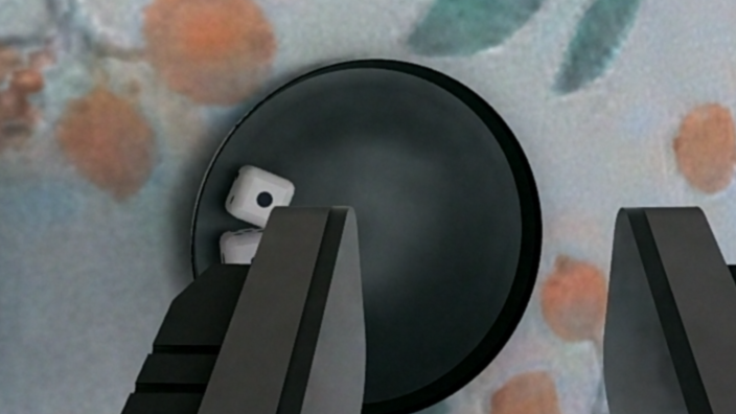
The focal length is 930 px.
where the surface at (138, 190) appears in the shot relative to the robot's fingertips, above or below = Above
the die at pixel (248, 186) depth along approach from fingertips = 10.6 cm
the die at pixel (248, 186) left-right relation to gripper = Left
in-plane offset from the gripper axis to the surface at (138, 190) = 7.5 cm left, then 5.6 cm down
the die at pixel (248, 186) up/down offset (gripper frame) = 5.2 cm down
